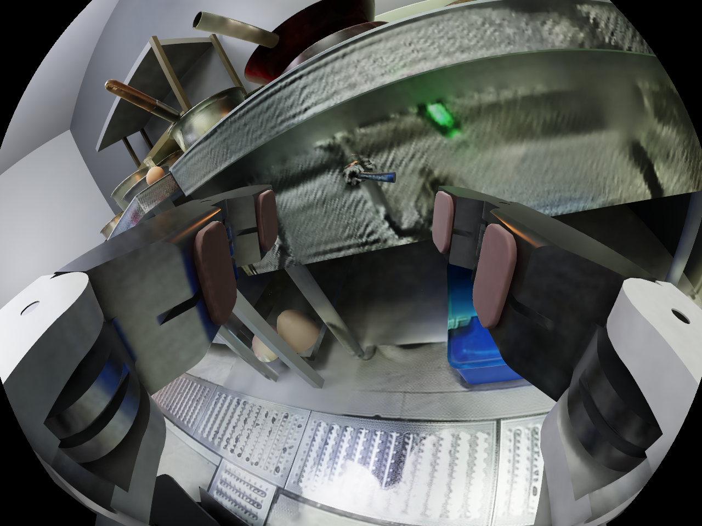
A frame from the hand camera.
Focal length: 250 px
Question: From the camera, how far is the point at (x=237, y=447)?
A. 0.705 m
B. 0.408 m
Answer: A.

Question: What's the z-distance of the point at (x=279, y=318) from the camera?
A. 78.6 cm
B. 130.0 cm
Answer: A.

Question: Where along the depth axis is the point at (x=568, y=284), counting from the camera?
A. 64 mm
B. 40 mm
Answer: B.

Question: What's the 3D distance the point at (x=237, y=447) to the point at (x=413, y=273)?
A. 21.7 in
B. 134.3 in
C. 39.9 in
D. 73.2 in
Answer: C.

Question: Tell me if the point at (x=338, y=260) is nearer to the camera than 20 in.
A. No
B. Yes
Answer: A.

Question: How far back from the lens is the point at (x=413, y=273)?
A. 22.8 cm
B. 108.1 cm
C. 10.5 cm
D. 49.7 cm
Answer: B.

